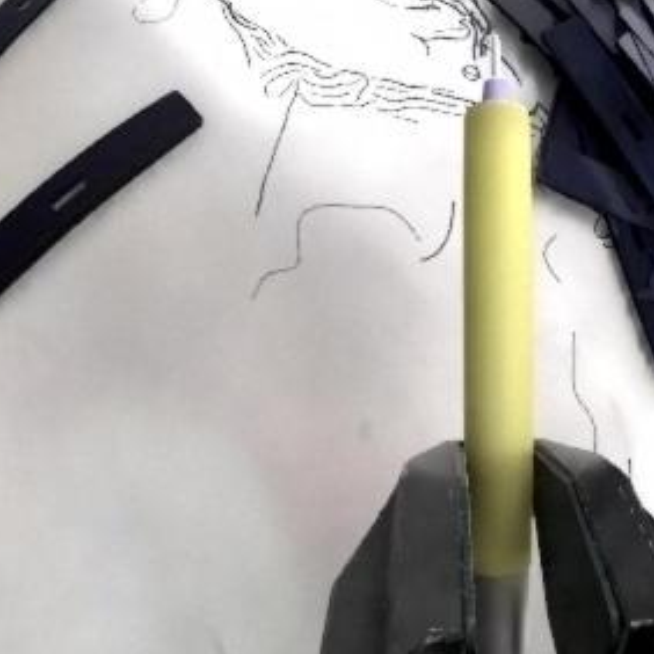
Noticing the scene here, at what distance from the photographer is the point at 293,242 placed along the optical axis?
16.6cm

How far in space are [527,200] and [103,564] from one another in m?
0.14

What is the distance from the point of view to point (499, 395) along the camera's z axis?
0.09 metres

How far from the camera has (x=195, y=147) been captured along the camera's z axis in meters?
0.17

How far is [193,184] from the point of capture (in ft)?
0.54

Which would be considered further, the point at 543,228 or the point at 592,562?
the point at 543,228

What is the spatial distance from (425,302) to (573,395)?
0.06 metres

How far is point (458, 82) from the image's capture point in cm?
19.1

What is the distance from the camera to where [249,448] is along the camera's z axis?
151 mm

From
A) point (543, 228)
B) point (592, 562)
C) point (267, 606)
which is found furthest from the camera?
point (543, 228)

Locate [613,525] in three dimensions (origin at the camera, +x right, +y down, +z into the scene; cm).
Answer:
(3.1, 2.3, 5.4)

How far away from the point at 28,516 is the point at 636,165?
0.752 ft

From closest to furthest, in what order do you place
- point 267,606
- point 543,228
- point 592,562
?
1. point 592,562
2. point 267,606
3. point 543,228

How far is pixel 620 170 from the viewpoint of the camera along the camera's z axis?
18.3 cm

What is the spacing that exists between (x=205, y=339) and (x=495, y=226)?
0.09 meters

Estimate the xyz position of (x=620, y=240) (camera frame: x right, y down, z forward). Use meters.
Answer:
(0.104, -0.032, 0.180)

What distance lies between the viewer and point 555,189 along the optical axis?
0.18 meters

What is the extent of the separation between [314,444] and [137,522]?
5.4 cm

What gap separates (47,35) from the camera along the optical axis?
0.17 metres

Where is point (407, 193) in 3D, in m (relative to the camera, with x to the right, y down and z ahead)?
(0.025, -0.043, 0.176)

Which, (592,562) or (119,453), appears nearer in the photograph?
(592,562)

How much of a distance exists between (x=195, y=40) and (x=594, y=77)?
14.6 cm

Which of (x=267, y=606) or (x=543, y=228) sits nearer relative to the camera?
(x=267, y=606)
